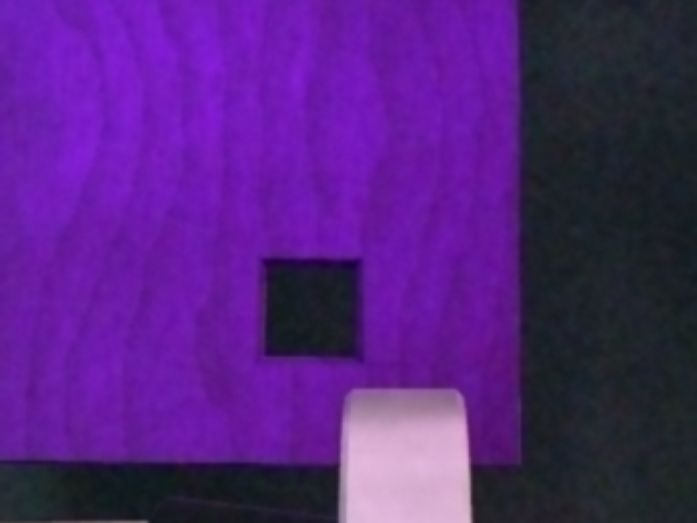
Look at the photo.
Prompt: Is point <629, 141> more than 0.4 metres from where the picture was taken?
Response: Nope.

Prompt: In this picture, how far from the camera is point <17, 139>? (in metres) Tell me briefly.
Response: Point <17, 139> appears at a camera distance of 0.176 metres.

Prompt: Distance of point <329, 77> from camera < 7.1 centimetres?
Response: Nope.

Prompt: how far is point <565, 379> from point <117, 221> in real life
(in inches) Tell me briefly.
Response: Point <565, 379> lies at a distance from point <117, 221> of about 3.2 inches.

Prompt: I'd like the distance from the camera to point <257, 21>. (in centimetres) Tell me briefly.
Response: Point <257, 21> is at a depth of 17.8 centimetres.

